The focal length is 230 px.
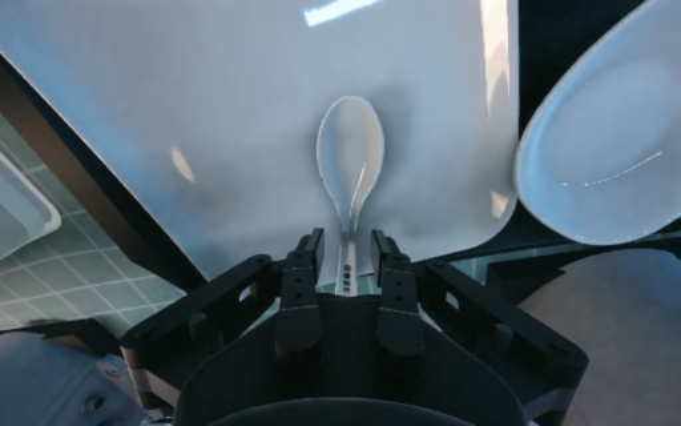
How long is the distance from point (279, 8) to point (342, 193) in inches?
4.15

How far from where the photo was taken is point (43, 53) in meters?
0.117

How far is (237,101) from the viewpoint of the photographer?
136 millimetres

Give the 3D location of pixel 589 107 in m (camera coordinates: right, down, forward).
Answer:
(0.148, -0.063, 0.135)

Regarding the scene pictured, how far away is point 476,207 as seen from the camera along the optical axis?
153 mm

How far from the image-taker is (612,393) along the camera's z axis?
13.8cm

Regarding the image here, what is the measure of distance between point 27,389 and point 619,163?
0.547 m

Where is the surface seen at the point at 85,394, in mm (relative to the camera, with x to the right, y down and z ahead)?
(-291, 208, 260)

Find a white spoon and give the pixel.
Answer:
(359,165)

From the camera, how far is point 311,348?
5.5 cm

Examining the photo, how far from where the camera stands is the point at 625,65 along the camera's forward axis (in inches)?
4.90

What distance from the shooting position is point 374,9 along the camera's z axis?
0.373ft

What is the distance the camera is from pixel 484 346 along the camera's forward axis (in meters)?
0.073

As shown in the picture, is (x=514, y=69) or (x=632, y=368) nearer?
(x=514, y=69)

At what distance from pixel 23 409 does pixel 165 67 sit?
1.163ft

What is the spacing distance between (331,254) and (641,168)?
0.714 feet

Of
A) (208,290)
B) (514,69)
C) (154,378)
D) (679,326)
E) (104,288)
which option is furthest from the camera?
(104,288)

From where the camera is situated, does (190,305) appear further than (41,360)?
No
